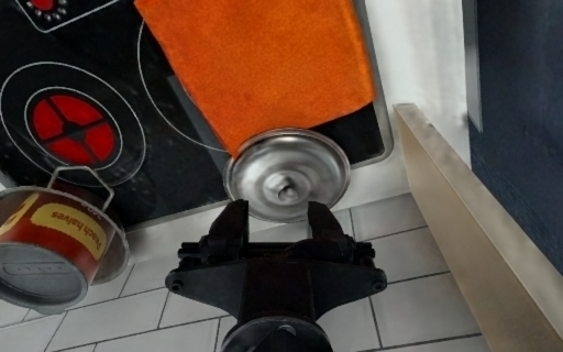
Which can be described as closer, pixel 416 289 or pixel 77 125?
pixel 416 289

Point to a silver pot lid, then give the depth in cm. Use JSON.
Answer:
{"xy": [323, 167], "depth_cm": 22.8}

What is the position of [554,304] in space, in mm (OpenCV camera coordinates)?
(77, 36, 96)

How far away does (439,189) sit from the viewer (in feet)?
0.540

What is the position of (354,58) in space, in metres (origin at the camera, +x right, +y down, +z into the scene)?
(0.040, -0.065, 0.188)

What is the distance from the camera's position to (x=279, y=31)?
183 millimetres

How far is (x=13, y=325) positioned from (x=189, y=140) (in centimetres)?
24.1

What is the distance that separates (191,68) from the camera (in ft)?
0.634

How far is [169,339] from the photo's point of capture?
0.227m

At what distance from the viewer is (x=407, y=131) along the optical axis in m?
0.196

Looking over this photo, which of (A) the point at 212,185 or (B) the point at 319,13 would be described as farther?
(A) the point at 212,185

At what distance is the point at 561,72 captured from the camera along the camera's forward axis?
0.245 meters

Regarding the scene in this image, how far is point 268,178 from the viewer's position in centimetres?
23.0

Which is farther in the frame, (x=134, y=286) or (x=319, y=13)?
(x=134, y=286)

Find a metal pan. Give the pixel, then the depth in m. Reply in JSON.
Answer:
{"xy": [13, 196], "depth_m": 0.235}

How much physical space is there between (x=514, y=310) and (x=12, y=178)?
12.16 inches

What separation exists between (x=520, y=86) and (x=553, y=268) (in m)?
0.258

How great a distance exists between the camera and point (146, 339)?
23.4cm

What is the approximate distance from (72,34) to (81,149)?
0.077 m
